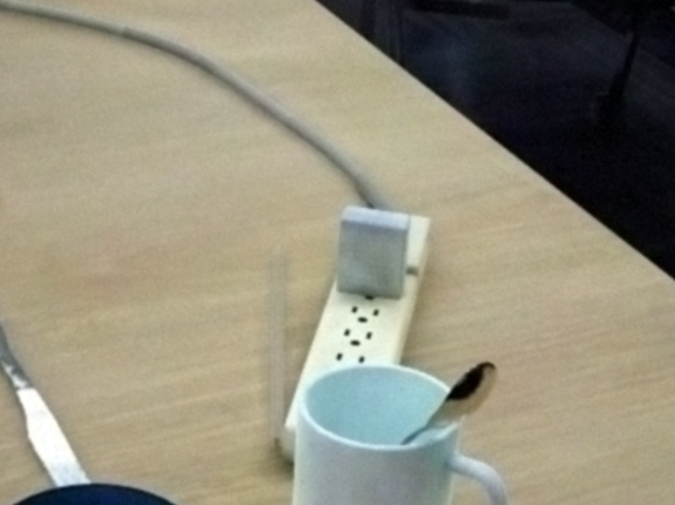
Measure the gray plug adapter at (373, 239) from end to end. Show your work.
Real size: about 5.1 cm
Edges: (369, 295), (376, 209)
Size in pixels = sqrt((376 - 369)^2 + (295 - 209)^2) = 86 px
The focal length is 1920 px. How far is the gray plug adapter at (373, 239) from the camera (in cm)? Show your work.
Distance = focal length * real size / size in pixels = 1920 * 5.1 / 86 = 113.9 cm
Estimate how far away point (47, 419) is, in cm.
104.0
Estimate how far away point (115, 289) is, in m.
1.172
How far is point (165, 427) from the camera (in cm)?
104.8
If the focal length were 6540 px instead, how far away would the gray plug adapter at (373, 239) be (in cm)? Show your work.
Distance = focal length * real size / size in pixels = 6540 * 5.1 / 86 = 387.8 cm
